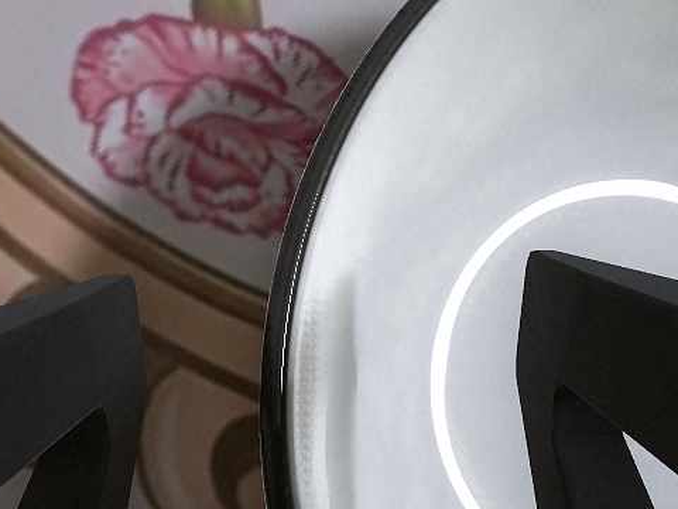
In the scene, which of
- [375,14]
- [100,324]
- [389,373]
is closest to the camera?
[100,324]

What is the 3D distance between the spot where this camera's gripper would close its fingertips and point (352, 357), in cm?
2.9

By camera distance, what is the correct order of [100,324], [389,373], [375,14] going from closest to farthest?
[100,324] → [389,373] → [375,14]

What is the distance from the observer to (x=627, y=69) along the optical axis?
12.5cm

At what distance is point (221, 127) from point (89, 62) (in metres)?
0.023

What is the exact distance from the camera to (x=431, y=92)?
0.336 feet

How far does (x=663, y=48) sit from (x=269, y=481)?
8.5 centimetres

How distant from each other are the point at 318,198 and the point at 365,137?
0.45 inches

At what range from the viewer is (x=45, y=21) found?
138mm

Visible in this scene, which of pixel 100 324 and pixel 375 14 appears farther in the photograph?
pixel 375 14

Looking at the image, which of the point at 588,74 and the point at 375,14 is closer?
the point at 588,74

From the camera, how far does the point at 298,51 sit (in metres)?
0.143

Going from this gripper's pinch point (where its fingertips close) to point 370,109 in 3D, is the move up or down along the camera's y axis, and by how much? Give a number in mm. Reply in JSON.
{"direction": "up", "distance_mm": 20}

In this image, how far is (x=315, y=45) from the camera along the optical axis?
143mm

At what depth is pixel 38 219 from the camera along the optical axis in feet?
0.438

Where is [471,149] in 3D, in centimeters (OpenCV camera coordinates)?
(1.9, -1.5, 12.5)

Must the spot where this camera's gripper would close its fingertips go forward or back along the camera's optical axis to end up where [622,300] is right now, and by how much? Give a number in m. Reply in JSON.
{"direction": "back", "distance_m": 0.031}

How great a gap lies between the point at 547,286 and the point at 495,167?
0.182 feet

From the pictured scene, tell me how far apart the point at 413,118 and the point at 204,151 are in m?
0.046

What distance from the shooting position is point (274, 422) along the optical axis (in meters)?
0.074

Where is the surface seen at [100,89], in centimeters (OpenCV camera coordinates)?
(-3.7, -2.6, 13.7)

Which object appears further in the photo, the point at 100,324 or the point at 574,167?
the point at 574,167

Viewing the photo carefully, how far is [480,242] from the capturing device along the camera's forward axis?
13.1 centimetres

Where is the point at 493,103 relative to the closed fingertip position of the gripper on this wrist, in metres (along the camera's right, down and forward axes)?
(0.022, -0.028, 0.032)

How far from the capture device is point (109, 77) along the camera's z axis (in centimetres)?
13.8

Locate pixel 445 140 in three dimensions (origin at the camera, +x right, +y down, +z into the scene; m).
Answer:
(0.014, -0.015, 0.119)
